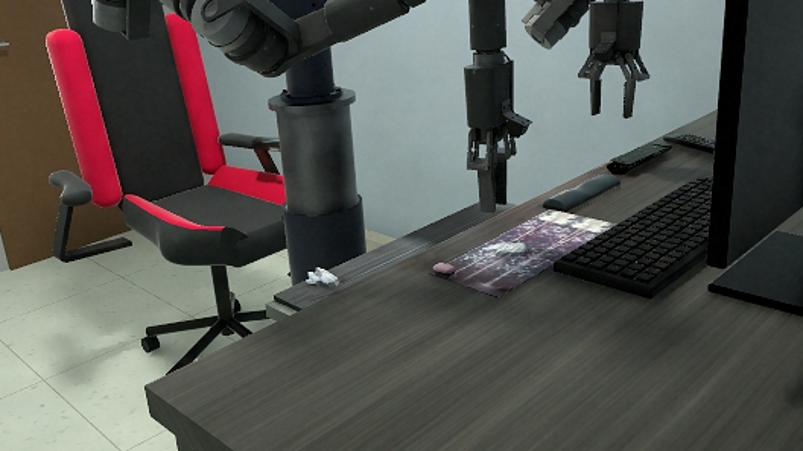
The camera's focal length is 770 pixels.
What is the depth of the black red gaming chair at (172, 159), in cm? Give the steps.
Actual span ≈ 63.3 cm
Edges: (77, 162), (270, 157)
Span in pixels = sqrt((270 - 77)^2 + (162 - 157)^2) = 193 px
Depth = focal length * actual span / span in pixels = 770 * 63.3 / 193 = 252.5 cm
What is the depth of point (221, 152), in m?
2.783
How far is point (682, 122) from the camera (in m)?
2.133
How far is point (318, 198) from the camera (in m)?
1.615
